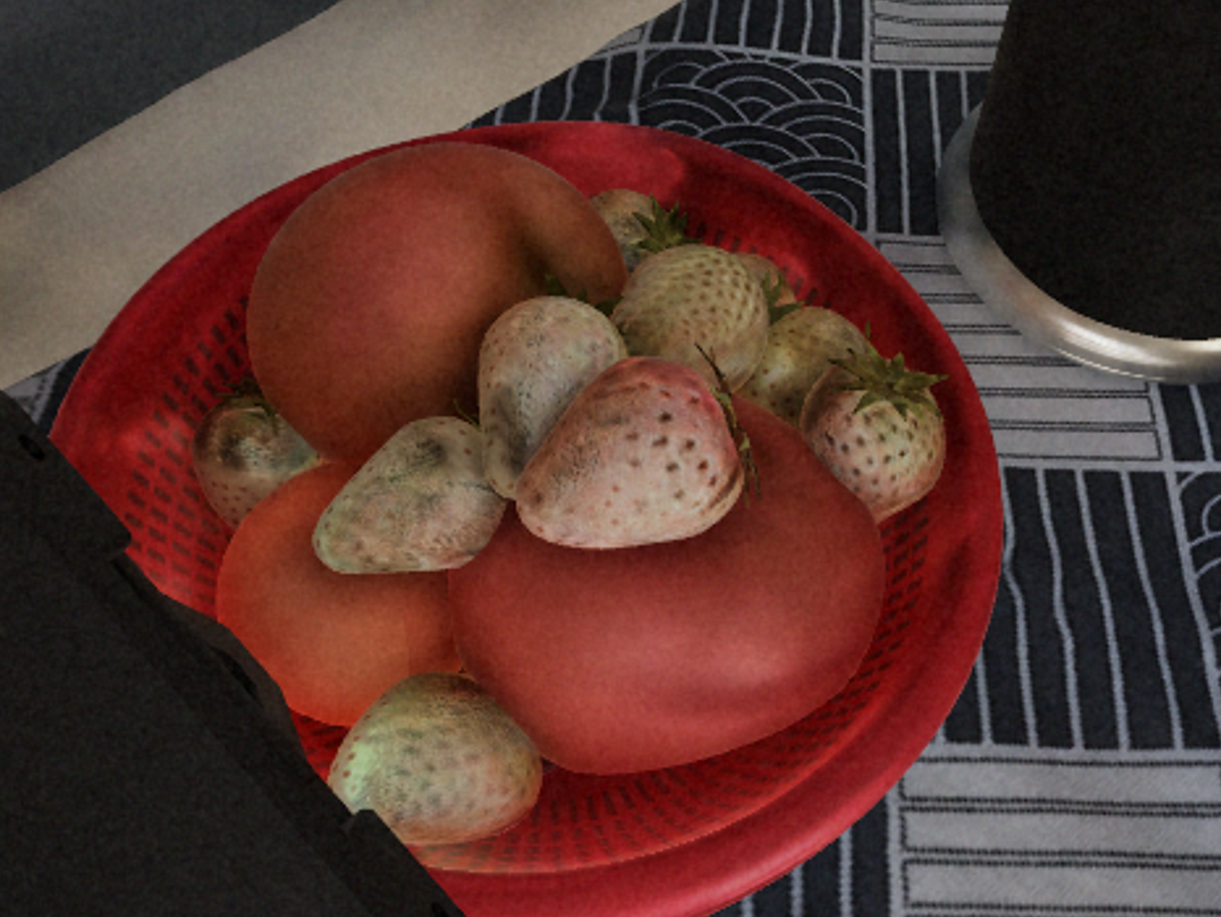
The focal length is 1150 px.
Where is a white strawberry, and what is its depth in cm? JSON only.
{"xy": [449, 789], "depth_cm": 18.7}
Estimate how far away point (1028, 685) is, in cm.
27.3
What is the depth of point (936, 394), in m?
0.243
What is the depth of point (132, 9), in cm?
35.5
